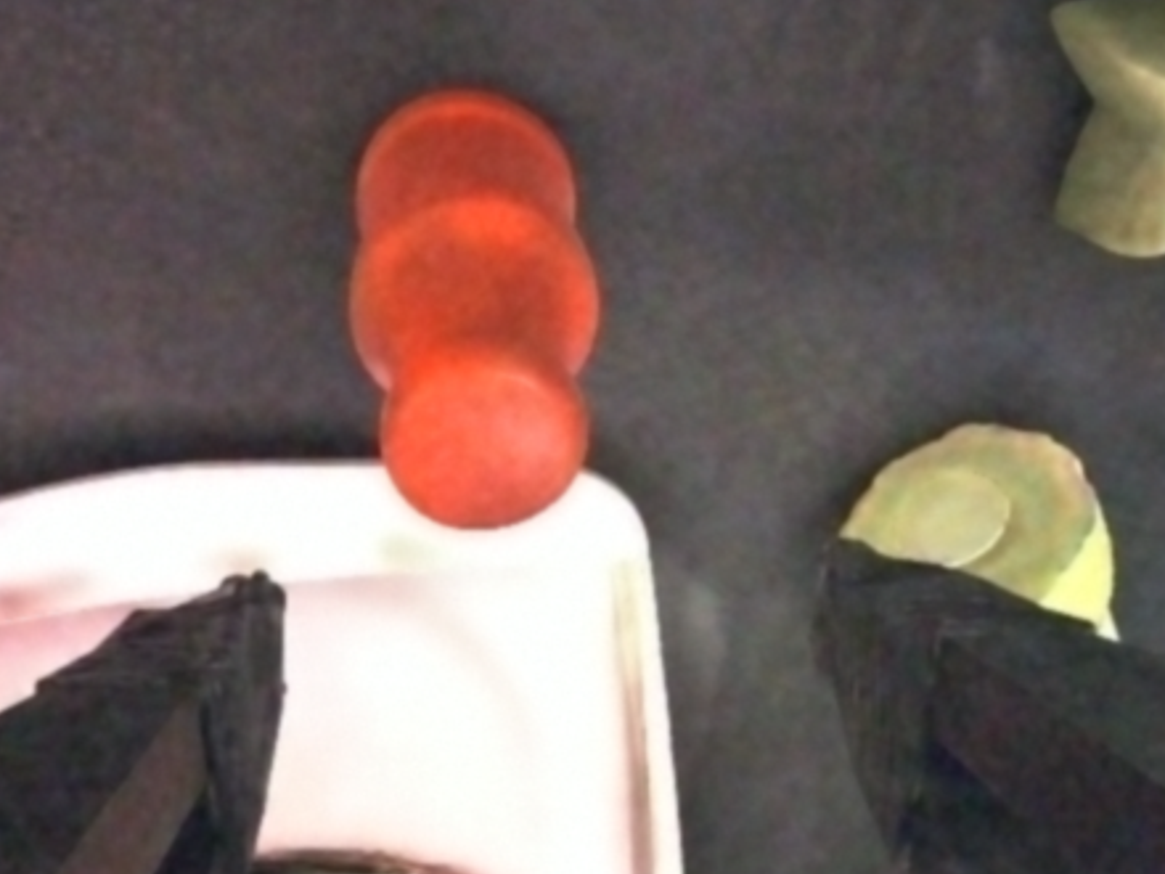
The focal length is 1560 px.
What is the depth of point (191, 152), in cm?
21.6
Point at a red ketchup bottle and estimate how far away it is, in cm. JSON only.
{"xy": [464, 221], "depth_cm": 17.6}
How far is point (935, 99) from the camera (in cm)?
21.6
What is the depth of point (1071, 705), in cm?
10.3
